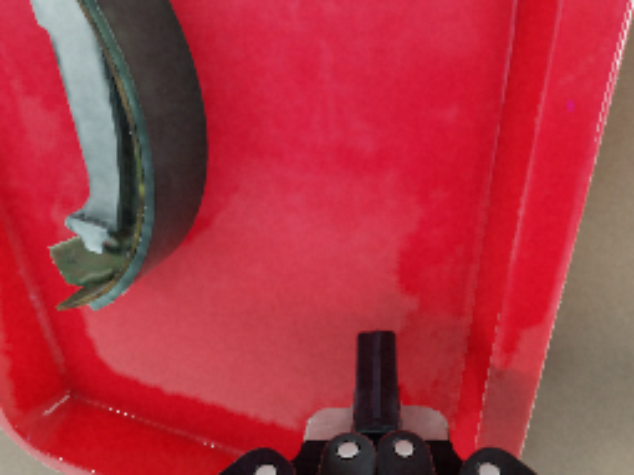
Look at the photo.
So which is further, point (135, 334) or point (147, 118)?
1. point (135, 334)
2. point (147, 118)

1. point (135, 334)

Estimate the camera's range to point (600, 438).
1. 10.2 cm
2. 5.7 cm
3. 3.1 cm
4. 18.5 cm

4. 18.5 cm

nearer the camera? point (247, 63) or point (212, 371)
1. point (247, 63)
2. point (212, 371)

1. point (247, 63)

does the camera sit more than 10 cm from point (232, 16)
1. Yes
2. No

1. Yes

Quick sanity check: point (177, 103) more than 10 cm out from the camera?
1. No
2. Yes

2. Yes

